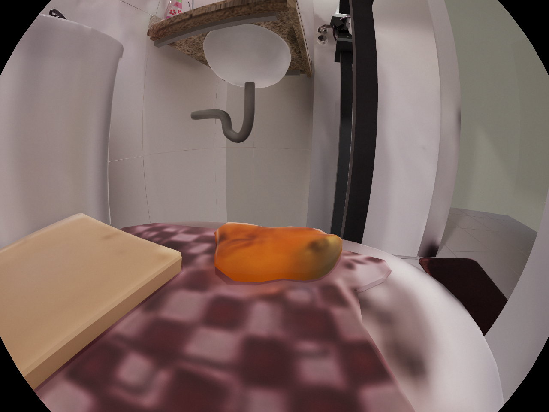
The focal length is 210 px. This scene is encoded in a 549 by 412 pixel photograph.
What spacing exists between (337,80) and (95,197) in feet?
3.211

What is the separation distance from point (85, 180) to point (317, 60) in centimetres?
98.8

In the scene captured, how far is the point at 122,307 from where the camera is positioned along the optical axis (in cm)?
10.3

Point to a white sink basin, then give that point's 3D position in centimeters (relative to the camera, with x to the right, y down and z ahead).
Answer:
(248,46), at (-7.7, -46.2, 48.2)

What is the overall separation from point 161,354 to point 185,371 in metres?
0.019

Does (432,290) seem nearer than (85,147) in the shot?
Yes

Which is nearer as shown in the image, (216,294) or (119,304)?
(119,304)

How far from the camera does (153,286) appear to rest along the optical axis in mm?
134

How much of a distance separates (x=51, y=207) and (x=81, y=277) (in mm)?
212

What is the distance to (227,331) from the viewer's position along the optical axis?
0.111 metres

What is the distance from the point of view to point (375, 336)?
0.111m

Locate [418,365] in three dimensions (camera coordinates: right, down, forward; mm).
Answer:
(89, 98, 80)

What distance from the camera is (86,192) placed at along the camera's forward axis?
0.857ft

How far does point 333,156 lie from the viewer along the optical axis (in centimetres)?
91.4

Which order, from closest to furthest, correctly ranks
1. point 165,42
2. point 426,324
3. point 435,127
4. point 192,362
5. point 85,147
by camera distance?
point 192,362, point 426,324, point 85,147, point 165,42, point 435,127

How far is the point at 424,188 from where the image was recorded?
812mm

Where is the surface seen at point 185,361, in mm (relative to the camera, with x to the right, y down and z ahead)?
(-49, 85, 85)

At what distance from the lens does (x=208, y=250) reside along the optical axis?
20.8cm
